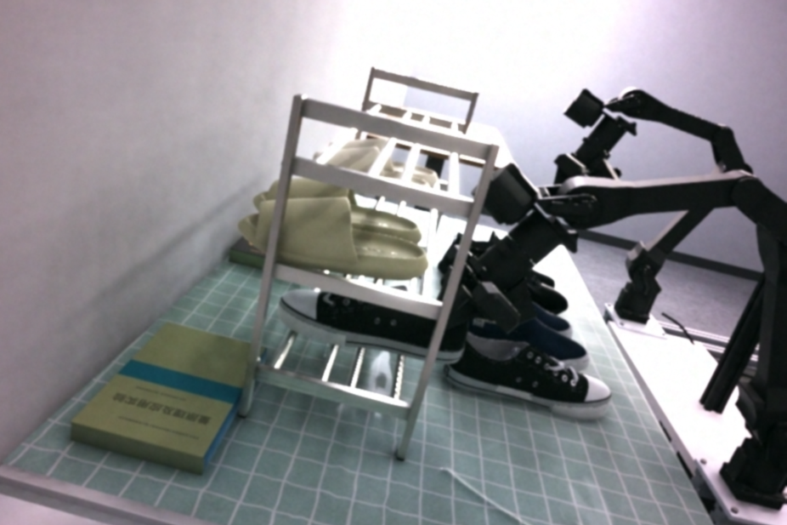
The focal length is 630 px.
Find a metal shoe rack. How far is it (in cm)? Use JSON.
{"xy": [258, 373], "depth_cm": 78.4}
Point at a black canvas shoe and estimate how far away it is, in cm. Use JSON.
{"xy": [515, 376], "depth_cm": 96.2}
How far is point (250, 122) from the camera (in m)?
1.19
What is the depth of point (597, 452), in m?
0.91
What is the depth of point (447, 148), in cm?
64.9
